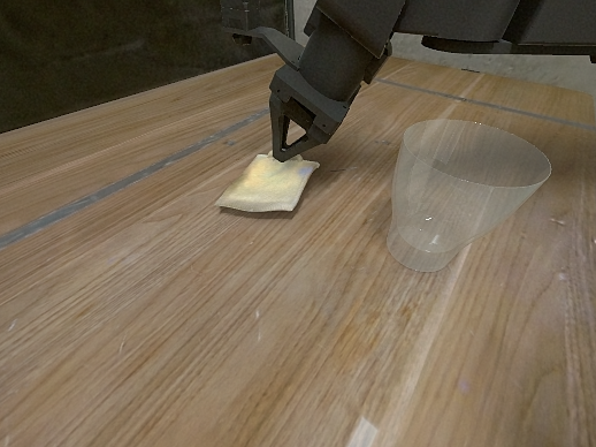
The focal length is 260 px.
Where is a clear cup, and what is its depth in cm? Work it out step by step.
Position in the image: (440, 207)
Opposite edges: (402, 140), (492, 230)
Size in pixels = sqrt((492 - 402)^2 + (230 - 140)^2) = 127 px
True size ≈ 9.0 cm
Depth = focal length * true size / size in pixels = 260 * 9.0 / 127 = 18.4 cm
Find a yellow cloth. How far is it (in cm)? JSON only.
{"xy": [267, 180], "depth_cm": 29.4}
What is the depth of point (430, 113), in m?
0.479
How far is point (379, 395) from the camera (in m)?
0.168
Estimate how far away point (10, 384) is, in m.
0.169
